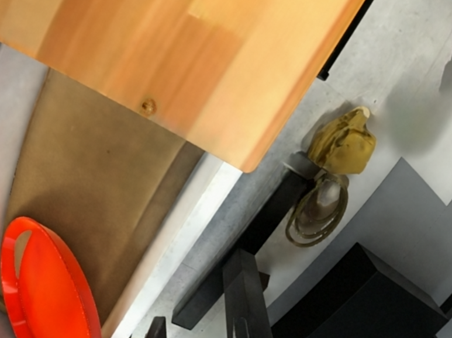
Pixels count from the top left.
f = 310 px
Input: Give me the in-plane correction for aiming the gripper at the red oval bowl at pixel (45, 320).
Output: 0.170 meters to the left and 0.056 meters down
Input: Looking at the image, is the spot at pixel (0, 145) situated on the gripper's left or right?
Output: Left
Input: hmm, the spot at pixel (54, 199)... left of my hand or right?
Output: Left
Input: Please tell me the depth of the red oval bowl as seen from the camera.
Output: 0.274 meters
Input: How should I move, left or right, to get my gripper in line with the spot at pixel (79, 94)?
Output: Left
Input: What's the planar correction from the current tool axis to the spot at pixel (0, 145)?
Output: 0.159 meters to the left and 0.121 meters up
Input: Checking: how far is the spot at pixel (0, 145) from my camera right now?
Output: 0.202 meters
